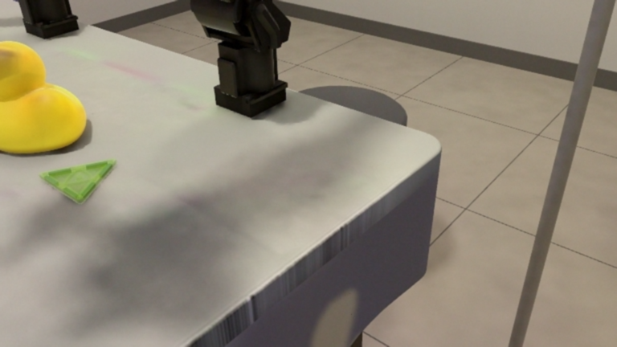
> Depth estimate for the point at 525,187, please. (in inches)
Approx. 71.6in.
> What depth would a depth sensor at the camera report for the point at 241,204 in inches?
Approx. 19.6in.
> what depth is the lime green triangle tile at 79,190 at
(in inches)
Approx. 20.1in.
